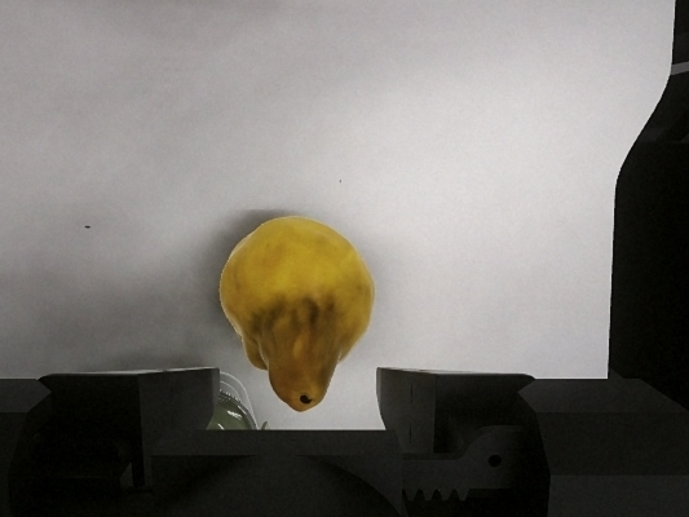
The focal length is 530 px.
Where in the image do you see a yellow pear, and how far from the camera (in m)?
[301,269], 0.217 m

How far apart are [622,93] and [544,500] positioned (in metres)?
0.223

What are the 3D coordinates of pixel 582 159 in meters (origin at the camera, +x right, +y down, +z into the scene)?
(0.119, -0.050, 0.271)

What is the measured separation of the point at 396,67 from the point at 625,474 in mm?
203

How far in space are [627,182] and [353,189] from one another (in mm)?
499

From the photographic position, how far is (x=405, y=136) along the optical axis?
264 millimetres

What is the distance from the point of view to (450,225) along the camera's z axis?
276mm

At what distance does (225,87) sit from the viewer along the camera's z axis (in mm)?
254

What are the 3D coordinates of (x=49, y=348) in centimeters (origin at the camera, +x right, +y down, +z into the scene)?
(-16.1, 4.9, 28.1)

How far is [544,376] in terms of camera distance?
29.9 centimetres

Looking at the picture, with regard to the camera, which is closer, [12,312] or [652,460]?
[652,460]

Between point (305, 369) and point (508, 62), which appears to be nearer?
point (305, 369)

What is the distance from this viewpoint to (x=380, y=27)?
0.252 m

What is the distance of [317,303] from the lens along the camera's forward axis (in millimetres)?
217

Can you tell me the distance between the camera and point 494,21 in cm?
25.4

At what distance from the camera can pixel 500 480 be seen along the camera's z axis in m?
0.122

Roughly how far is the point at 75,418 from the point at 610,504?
12.6 centimetres
